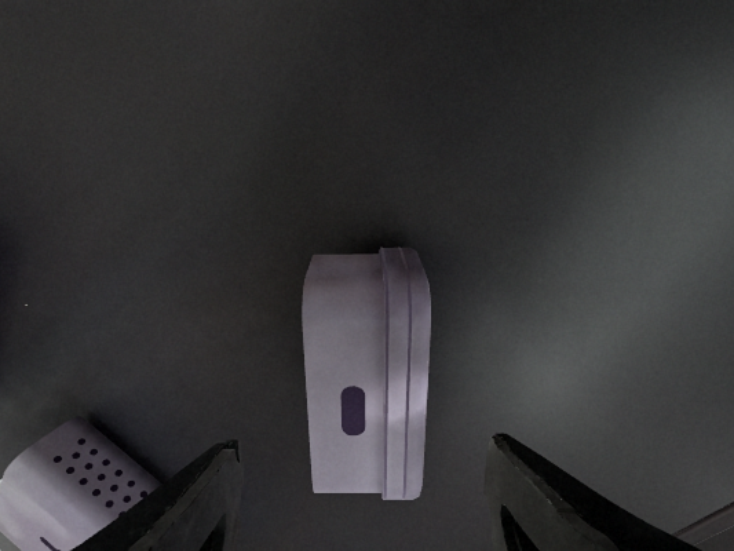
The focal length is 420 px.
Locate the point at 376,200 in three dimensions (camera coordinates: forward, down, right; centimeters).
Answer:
(13.9, -2.5, 0.3)

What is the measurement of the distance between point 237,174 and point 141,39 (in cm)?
5.7

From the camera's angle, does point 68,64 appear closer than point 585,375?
No

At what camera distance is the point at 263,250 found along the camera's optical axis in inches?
6.30

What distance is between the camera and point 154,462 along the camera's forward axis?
22.9 cm

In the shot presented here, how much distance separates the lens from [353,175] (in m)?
0.14

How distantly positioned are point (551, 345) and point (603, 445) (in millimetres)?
40

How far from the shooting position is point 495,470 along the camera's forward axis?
8.4cm

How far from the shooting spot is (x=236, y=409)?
19.4cm

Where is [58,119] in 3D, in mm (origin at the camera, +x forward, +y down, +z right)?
(171, -64, -127)

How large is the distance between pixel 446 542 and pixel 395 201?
144 mm

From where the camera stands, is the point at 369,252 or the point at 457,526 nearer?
the point at 369,252

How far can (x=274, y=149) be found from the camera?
145 millimetres

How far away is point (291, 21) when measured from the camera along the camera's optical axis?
0.13m

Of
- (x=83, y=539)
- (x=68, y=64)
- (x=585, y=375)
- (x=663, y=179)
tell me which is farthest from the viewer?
(x=83, y=539)

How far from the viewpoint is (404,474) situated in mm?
119

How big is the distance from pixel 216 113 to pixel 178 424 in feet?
0.50
